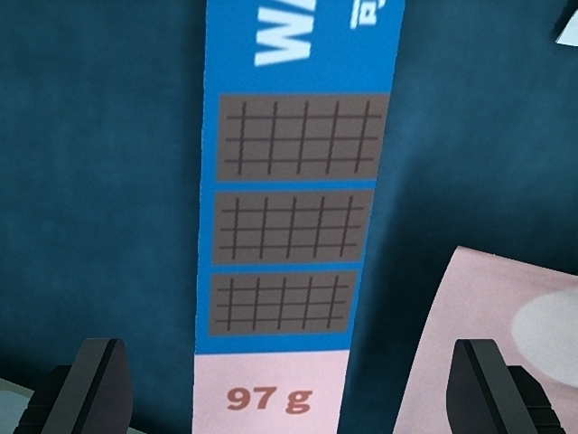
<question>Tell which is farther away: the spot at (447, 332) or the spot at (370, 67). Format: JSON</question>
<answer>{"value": "spot at (447, 332)"}</answer>
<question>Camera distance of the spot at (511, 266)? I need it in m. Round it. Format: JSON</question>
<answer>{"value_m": 0.18}</answer>
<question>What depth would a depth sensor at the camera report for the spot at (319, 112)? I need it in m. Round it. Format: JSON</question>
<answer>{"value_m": 0.15}</answer>
